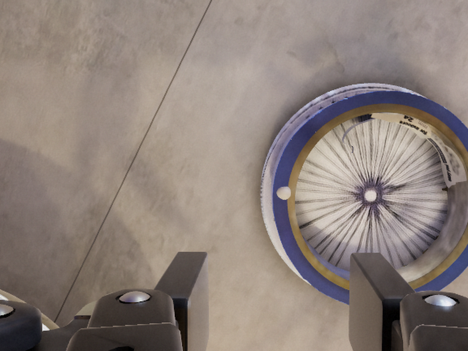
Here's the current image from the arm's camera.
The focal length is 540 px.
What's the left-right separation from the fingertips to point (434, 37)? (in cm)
right by 7.8
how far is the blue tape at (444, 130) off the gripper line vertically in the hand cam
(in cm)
up by 3.8
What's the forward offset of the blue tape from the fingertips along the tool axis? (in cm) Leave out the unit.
10.4
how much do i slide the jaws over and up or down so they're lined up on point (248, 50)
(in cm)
left by 1.0, up by 7.6
